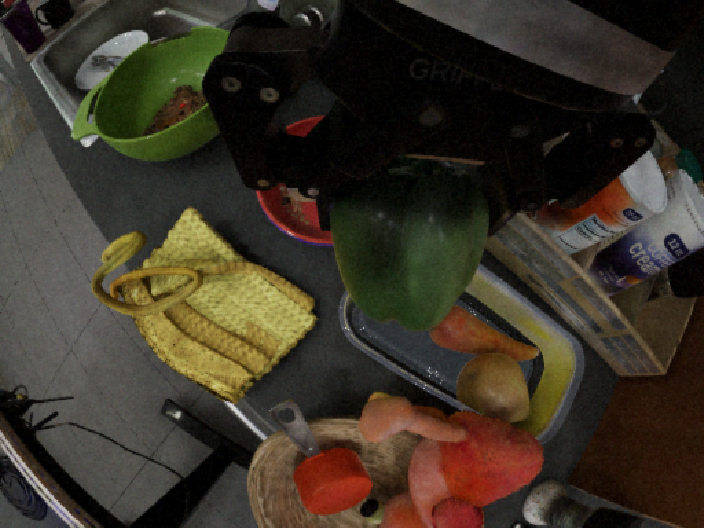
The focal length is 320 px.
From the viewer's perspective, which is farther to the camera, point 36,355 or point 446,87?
point 36,355

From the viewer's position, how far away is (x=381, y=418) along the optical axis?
178 mm

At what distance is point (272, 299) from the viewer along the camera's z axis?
28.5 centimetres

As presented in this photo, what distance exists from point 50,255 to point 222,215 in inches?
61.78

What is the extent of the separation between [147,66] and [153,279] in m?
0.292

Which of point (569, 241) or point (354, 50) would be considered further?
point (569, 241)

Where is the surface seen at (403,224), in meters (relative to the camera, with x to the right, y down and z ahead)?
(0.020, -0.015, 0.122)

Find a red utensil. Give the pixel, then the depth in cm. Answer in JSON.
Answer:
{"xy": [319, 491], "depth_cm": 19.6}

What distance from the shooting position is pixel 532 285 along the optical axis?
1.050ft

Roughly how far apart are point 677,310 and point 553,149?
1.254ft

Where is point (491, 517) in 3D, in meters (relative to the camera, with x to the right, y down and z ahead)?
(0.160, 0.290, 0.256)

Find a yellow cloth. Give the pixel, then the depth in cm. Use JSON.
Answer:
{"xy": [219, 293], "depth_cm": 27.8}

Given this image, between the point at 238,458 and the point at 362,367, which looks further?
the point at 238,458

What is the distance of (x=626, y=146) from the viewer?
2.86 inches

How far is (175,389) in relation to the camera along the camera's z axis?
1.016 metres

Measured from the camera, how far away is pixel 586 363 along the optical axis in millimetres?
312

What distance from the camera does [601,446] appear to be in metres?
0.262

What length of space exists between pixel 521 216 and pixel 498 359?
13.0 cm

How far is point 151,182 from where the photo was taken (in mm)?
321
